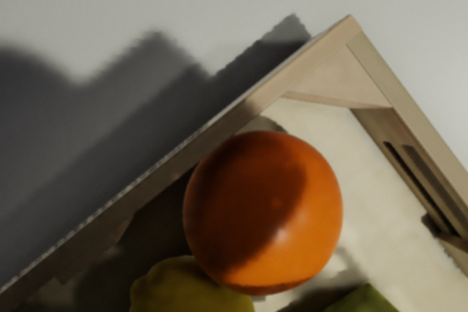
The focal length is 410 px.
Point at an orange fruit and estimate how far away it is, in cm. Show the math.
Position in the image: (254, 183)
Opposite edges: (263, 130), (263, 295)
Size in pixels = 295 - 130 = 165 px
True size ≈ 6.7 cm
Depth = focal length * true size / size in pixels = 410 * 6.7 / 165 = 16.6 cm
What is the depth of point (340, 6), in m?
0.22
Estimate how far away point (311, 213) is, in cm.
15.3
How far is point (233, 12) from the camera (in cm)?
21.6
